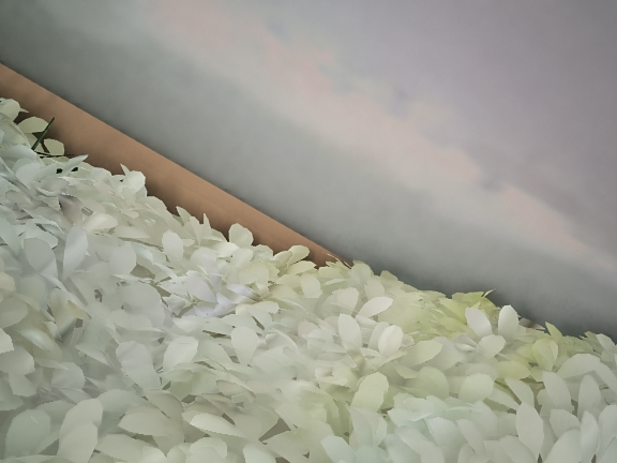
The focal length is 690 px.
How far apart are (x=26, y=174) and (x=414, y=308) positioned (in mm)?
130

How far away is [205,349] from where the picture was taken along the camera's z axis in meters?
0.17

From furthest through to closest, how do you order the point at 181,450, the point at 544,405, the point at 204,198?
1. the point at 204,198
2. the point at 544,405
3. the point at 181,450

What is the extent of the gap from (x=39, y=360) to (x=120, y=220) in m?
0.08

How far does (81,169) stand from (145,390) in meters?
0.12

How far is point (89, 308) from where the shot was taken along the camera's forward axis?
17.2cm

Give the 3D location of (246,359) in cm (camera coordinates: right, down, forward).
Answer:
(-1.5, 3.2, 17.2)

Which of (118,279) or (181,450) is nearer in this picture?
(181,450)

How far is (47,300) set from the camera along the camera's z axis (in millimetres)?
164

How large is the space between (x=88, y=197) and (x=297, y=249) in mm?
77

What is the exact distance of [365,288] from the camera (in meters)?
0.23

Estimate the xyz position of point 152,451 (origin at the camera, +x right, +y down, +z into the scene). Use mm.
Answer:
(-29, 41, 127)

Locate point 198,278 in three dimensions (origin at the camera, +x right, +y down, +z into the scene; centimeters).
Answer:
(-3.3, 1.4, 20.9)

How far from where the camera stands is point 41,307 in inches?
6.43

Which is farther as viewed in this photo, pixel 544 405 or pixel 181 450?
pixel 544 405

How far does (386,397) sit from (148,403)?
0.06 metres

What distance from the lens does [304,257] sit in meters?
0.26

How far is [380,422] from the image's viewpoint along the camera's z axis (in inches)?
5.85

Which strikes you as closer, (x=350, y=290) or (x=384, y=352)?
(x=384, y=352)

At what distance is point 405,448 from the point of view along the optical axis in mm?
139

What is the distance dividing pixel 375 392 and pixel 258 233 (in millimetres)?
115

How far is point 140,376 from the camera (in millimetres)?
152

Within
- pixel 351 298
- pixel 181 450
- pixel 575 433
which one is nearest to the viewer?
pixel 181 450
